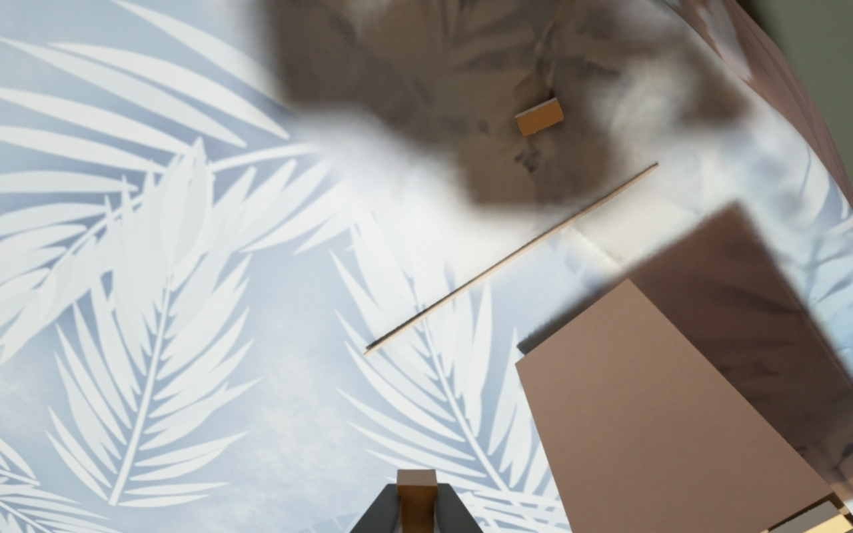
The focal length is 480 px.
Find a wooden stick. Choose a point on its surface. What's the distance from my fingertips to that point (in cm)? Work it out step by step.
Where the fingertips would meet: at (420, 493), depth ~ 12.3 cm
Wooden stick: at (488, 273), depth ~ 26.8 cm
Ahead = object depth - fingertip depth = 26.8 - 12.3 = 14.5 cm
Right of the fingertips ~ 3.6 cm
Down from the fingertips ~ -5.5 cm
Straight-line distance = sqrt(ahead**2 + right**2 + down**2) = sqrt(14.5**2 + 3.6**2 + (-5.5)**2) = 15.9 cm
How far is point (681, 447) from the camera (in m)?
0.179
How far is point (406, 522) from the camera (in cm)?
12.0
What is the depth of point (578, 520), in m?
0.188
